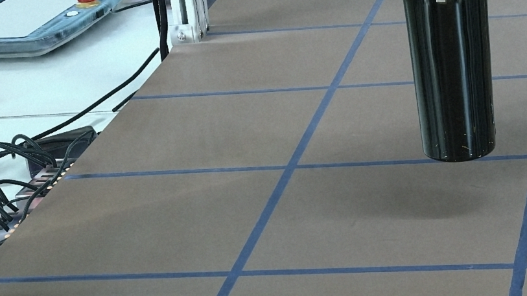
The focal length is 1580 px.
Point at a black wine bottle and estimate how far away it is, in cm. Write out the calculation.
Pixel: (453, 104)
Opposite edges: (409, 50), (489, 40)
Span in pixels = sqrt((489 - 409)^2 + (50 - 40)^2) = 81 px
Real span: about 6.9 cm
Distance from the camera = focal length * real span / span in pixels = 1580 * 6.9 / 81 = 134.6 cm
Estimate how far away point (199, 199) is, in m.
1.503
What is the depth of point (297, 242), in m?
1.376
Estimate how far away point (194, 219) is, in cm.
145.4
